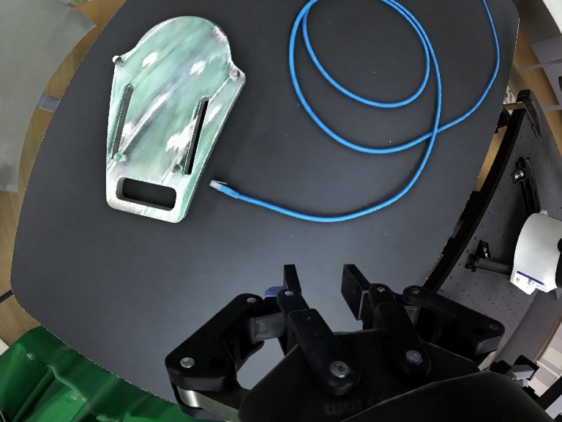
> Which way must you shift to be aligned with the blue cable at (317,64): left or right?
Right.
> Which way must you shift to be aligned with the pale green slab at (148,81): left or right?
Left.
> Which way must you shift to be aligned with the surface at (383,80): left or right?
Right.
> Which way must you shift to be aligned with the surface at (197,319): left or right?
Left.
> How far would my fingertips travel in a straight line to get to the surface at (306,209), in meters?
0.200 m.
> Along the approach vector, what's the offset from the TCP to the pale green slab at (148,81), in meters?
0.158 m.
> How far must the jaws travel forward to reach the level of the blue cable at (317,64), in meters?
0.197 m.
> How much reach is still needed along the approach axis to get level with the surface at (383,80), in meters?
0.214 m.
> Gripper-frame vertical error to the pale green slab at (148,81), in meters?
0.189 m up.
